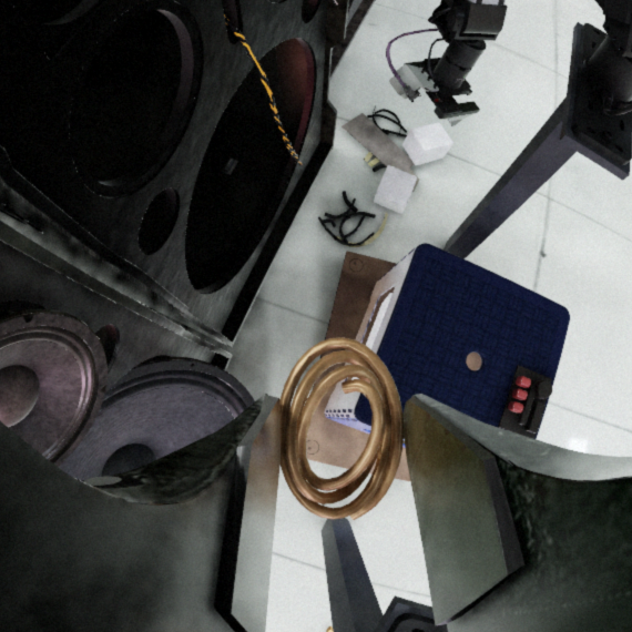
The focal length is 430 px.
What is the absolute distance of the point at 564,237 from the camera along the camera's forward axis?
936 mm

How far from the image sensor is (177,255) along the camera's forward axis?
19.32 inches

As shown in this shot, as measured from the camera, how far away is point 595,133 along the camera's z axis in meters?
0.325

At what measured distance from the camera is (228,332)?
2.753 feet

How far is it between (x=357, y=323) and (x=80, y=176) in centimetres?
61.1

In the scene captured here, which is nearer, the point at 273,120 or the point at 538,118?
the point at 273,120

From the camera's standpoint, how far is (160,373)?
1.838 feet

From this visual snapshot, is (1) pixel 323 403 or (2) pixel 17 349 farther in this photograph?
(1) pixel 323 403

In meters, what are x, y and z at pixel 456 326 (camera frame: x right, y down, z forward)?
(0.179, 0.014, 0.531)

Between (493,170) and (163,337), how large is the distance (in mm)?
861

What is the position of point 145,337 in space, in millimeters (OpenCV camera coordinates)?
(-199, 26, 478)

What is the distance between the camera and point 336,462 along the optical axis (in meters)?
0.765

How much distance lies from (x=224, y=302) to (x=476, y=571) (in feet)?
2.436

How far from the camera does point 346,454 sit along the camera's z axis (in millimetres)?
768

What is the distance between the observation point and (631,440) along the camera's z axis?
84.6cm

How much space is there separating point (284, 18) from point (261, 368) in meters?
0.638

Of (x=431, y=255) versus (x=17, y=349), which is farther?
(x=431, y=255)
